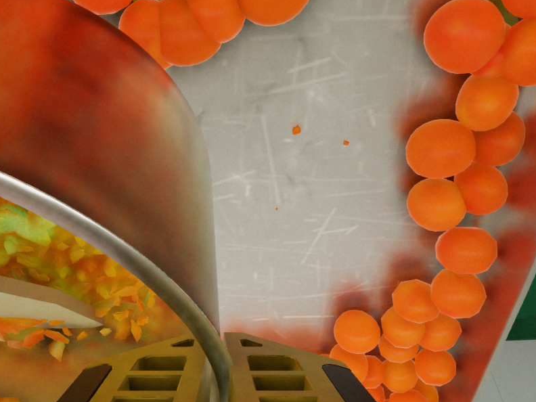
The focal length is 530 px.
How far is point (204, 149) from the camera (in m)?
0.17
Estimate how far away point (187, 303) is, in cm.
10.0
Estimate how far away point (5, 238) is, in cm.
18.0
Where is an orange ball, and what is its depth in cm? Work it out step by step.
Location: (472, 102)
Opposite edges: (460, 90), (509, 115)
Size in the image = sqrt((509 - 460)**2 + (115 - 90)**2) = 55 px
Physical size ~ 2.4 cm
Depth = focal length * physical size / size in the image = 530 * 2.4 / 55 = 23.1 cm
